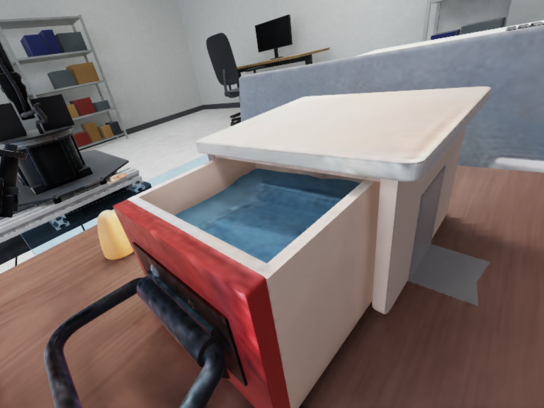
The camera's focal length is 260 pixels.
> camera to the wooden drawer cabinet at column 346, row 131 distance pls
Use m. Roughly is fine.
0.15
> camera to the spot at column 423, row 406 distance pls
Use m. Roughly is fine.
0.12
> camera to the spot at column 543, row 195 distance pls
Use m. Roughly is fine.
0.25
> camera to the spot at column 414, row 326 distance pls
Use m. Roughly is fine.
0.16
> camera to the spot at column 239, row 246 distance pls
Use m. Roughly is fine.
0.13
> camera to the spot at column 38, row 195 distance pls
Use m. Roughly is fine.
0.35
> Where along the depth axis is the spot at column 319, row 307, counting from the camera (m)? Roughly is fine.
0.11
